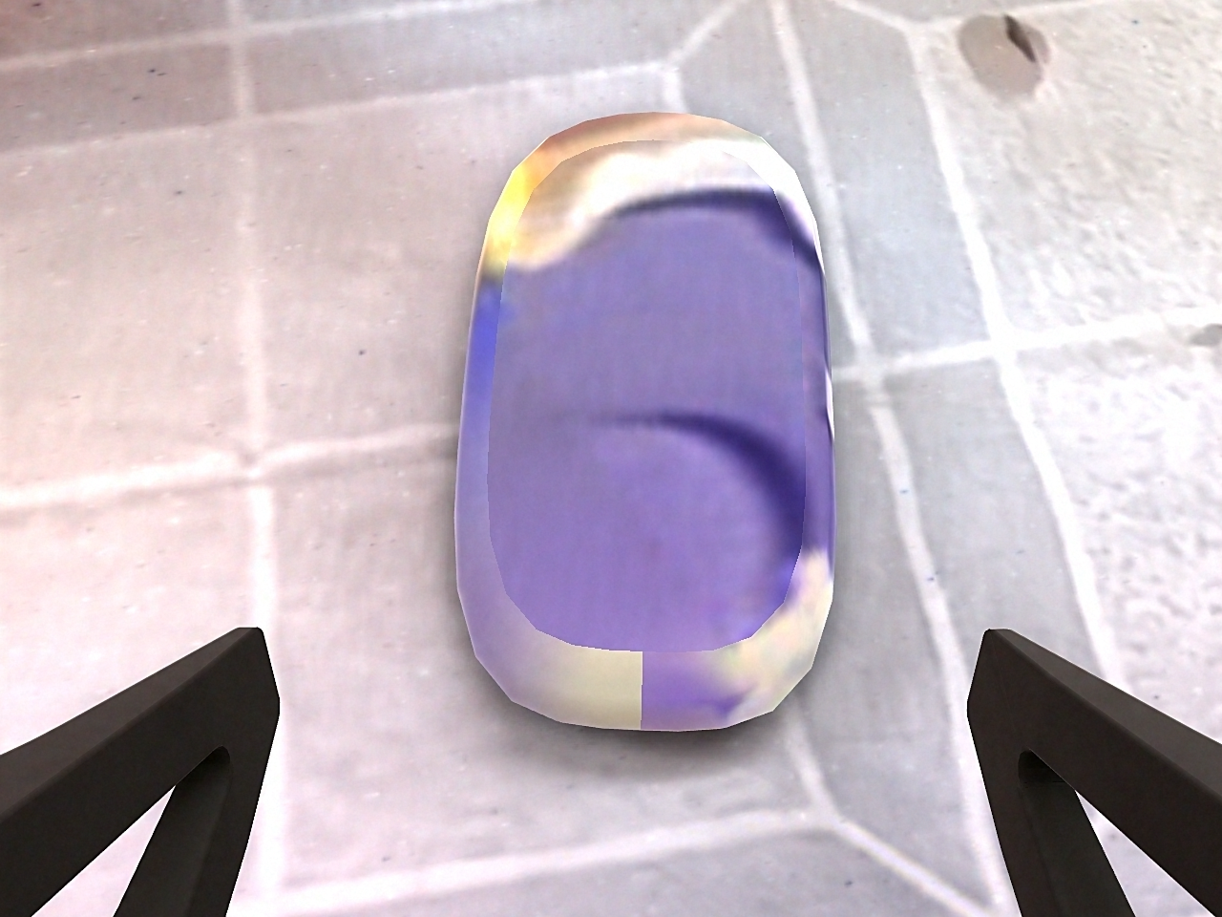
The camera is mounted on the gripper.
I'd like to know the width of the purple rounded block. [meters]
0.070 m.

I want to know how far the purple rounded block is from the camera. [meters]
0.170 m.

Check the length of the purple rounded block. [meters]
0.124 m.

